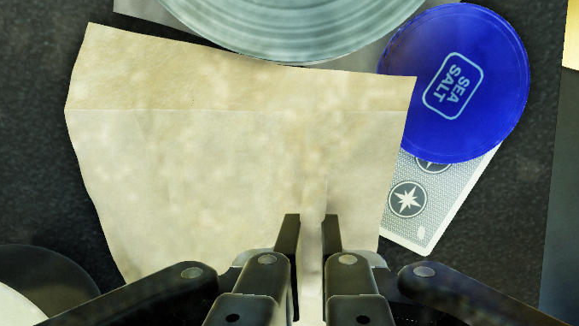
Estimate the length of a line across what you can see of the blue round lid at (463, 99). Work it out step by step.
Physical span ≈ 8.6 cm
Edges: (433, 6), (481, 155)
Apparent span = √((481 − 433)² + (155 − 6)²) = 157 px
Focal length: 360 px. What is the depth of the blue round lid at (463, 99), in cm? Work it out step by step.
Depth = focal length × physical span ÷ apparent span = 360 × 8.6 ÷ 157 = 19.7 cm
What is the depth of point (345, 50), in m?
0.16
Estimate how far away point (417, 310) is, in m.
0.09
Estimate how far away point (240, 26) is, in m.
0.15
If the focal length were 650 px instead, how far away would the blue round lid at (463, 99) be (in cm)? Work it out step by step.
Depth = focal length × physical span ÷ apparent span = 650 × 8.6 ÷ 157 = 35.6 cm
